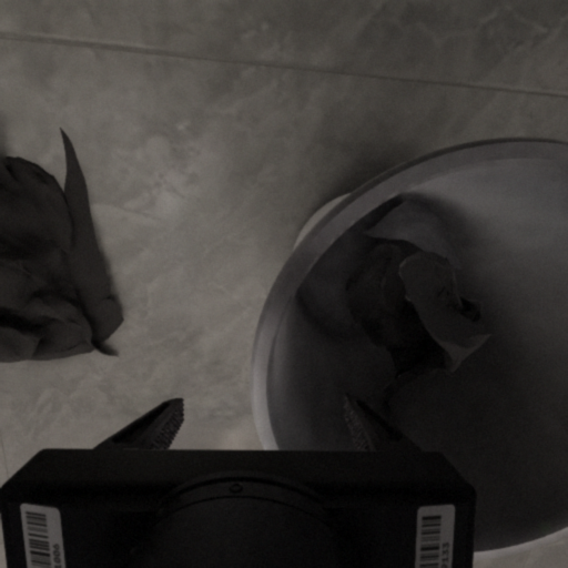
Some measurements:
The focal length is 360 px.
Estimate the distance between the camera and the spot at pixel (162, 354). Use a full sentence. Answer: Along the camera's viewing axis, the spot at pixel (162, 354) is 444 mm out.
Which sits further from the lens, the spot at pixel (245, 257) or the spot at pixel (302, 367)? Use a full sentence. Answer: Of the spot at pixel (302, 367) and the spot at pixel (245, 257), the one with the larger depth is the spot at pixel (245, 257).
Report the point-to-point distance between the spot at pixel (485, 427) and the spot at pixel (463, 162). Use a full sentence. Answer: The spot at pixel (463, 162) lies at a distance from the spot at pixel (485, 427) of about 215 mm.
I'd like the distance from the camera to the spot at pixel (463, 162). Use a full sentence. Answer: The camera is separated from the spot at pixel (463, 162) by 146 mm.
